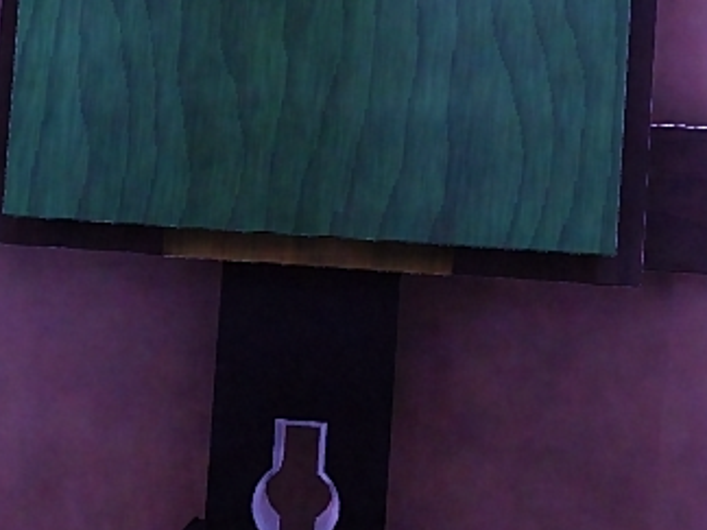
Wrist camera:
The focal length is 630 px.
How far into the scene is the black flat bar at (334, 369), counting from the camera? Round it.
9 cm
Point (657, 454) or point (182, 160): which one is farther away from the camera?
point (657, 454)
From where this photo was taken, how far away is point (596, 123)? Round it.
8 cm
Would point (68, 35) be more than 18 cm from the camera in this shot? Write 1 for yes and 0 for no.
0
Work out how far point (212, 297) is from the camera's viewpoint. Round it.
13 cm
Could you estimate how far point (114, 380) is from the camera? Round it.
13 cm
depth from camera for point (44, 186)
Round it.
8 cm
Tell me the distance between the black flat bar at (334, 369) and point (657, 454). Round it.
8 cm
